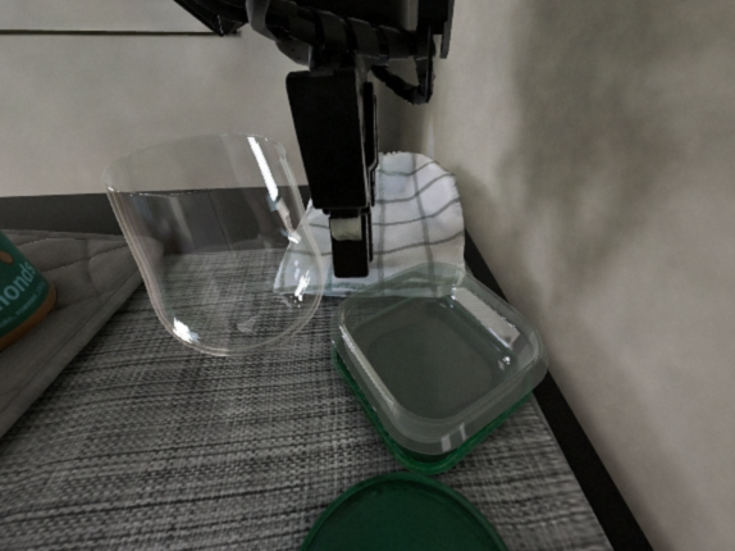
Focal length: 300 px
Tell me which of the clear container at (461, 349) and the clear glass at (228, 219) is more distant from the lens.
The clear container
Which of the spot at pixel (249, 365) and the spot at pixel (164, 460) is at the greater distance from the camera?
The spot at pixel (249, 365)
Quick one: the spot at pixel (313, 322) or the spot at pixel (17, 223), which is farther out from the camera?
The spot at pixel (17, 223)
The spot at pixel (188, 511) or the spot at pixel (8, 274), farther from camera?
The spot at pixel (8, 274)
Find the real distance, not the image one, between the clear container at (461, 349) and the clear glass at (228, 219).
139 mm
